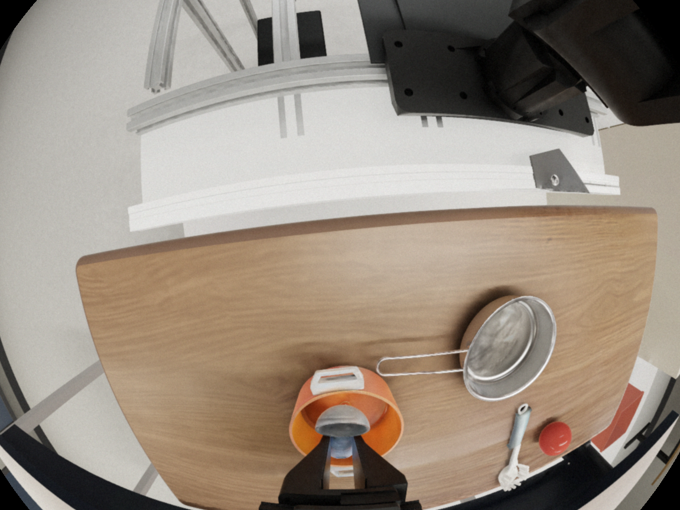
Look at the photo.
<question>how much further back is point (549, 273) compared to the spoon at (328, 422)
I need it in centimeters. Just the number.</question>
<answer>5.6</answer>
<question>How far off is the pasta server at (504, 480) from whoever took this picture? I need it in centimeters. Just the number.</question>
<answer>22.3</answer>
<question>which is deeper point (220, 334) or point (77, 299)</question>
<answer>point (77, 299)</answer>
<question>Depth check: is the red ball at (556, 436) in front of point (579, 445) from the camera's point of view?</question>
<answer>Yes.</answer>
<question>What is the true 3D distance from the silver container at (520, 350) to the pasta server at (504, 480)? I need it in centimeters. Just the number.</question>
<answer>21.2</answer>
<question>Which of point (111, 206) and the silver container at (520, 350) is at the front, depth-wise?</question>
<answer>silver container at (520, 350)</answer>
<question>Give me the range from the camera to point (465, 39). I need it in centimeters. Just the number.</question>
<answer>14.4</answer>
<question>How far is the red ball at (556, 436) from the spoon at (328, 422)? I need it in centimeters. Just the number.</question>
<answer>29.1</answer>
